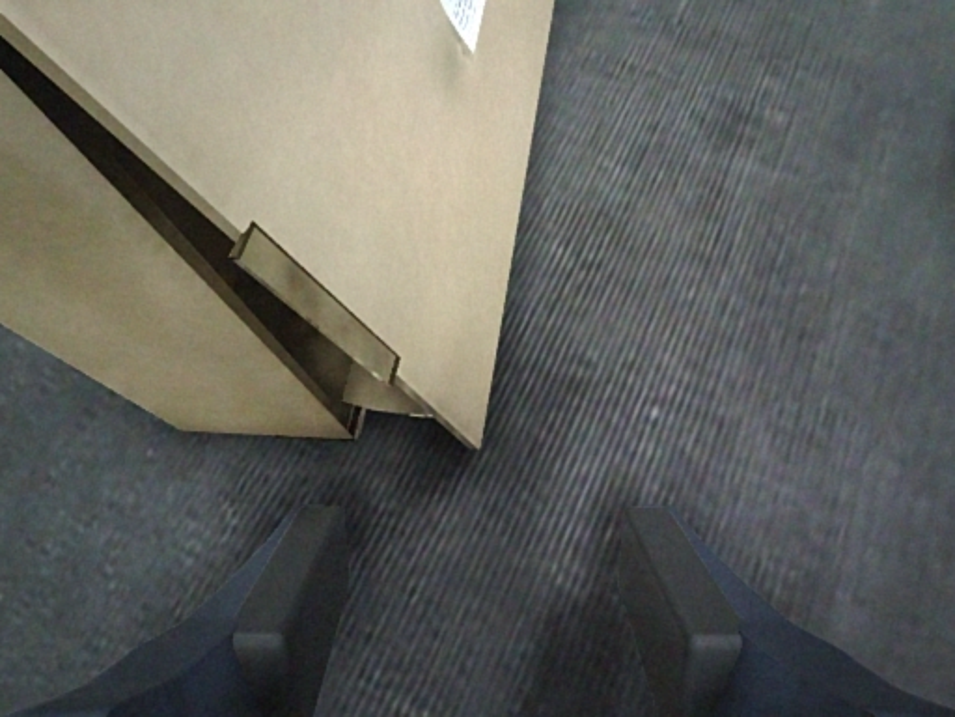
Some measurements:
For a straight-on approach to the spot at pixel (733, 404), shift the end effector 7.5 centimeters right and 1.5 centimeters up.
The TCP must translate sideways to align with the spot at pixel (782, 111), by 11.4 centimeters right.
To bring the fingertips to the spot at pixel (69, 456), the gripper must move 11.9 centimeters left, 0.2 centimeters up and 3.7 centimeters forward.
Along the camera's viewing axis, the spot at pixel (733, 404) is 17.1 centimeters out.
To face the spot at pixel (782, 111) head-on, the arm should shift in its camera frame up.
